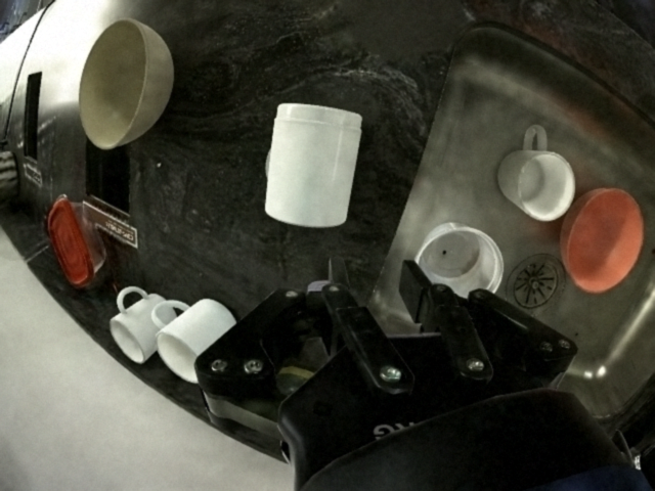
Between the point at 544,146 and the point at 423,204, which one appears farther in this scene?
the point at 423,204

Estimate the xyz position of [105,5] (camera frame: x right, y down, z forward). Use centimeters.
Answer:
(-35.9, -38.9, 24.7)

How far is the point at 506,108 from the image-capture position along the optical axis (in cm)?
30.4

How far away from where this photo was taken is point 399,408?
0.209 feet

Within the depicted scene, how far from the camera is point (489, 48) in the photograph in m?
0.239

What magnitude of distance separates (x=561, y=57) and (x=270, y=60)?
0.281 meters

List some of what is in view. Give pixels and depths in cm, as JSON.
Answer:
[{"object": "white mug", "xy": [307, 160], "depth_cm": 19.3}, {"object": "cream bowl", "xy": [110, 114], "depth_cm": 26.9}, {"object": "red bowl", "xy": [599, 266], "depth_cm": 30.2}, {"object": "sink basket strainer", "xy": [538, 282], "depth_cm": 39.0}]

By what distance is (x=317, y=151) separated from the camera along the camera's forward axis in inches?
7.50

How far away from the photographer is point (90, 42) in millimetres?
277

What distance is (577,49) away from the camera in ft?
0.485

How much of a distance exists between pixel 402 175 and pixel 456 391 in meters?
0.205

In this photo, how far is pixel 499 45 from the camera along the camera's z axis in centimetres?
21.5

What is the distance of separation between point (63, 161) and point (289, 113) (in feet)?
1.752

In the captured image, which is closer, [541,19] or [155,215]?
[541,19]

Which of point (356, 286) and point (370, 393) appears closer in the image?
point (370, 393)

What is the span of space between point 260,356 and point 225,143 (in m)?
0.261

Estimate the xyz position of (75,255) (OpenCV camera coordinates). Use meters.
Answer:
(-0.448, 0.017, 0.373)

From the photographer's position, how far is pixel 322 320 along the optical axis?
12.1cm
